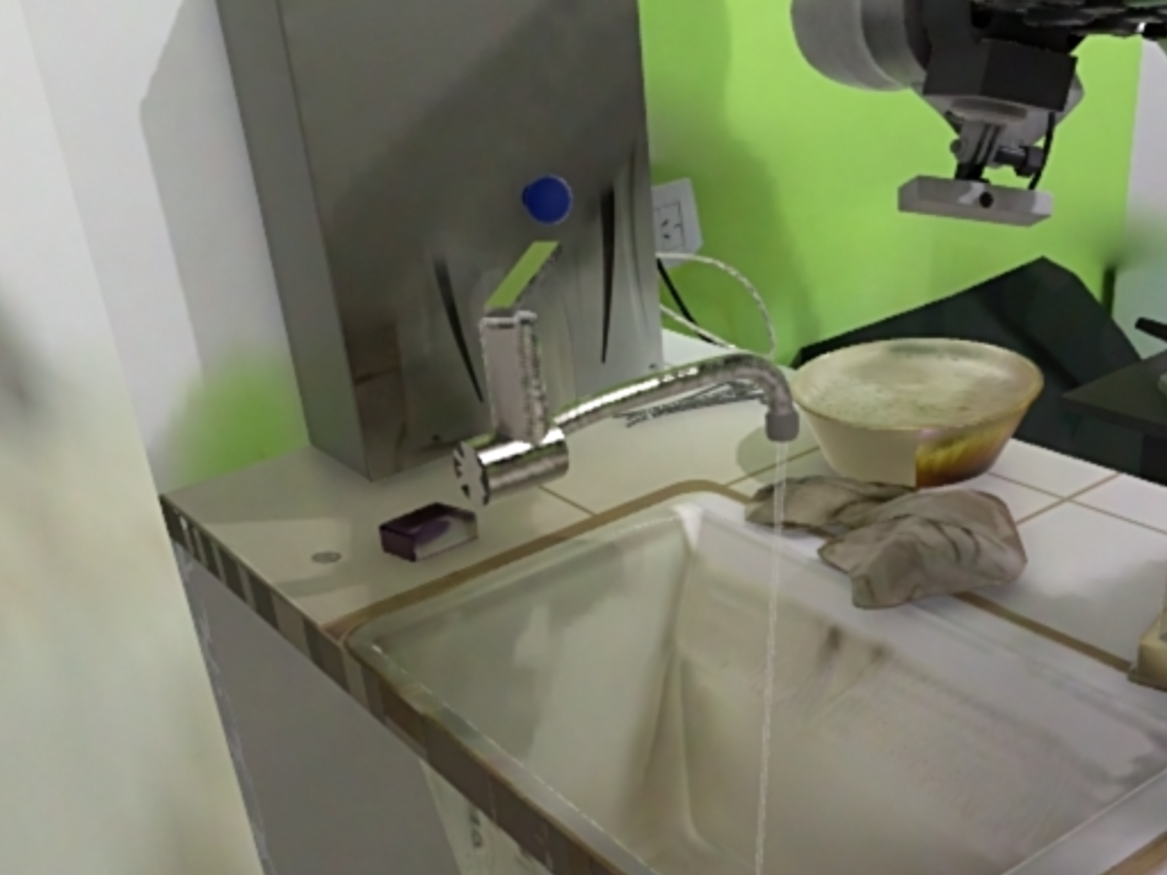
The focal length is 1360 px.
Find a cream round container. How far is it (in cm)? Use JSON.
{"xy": [846, 403], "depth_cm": 111.4}
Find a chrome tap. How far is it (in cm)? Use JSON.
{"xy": [492, 474], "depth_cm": 66.1}
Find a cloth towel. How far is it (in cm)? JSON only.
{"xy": [953, 531], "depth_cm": 93.5}
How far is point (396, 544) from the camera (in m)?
1.052
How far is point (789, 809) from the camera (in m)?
1.025
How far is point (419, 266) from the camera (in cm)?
113.3
